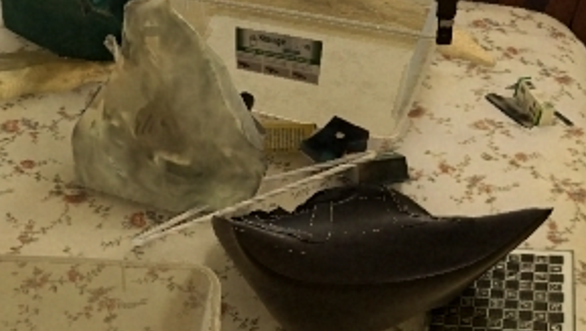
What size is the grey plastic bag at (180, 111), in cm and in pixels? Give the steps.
Actual span ≈ 27.2 cm
Opposite edges: (99, 84), (263, 139)
Apparent span = √((263 - 99)² + (139 - 84)²) = 173 px
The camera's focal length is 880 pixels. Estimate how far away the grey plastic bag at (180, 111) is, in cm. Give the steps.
Distance = focal length · actual span / apparent span = 880 · 27.2 / 173 = 138.4 cm
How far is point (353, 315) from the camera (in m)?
1.124
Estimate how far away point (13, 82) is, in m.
1.676
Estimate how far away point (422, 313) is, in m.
1.292
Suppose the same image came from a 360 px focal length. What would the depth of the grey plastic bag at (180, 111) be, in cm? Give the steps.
Distance = focal length · actual span / apparent span = 360 · 27.2 / 173 = 56.6 cm
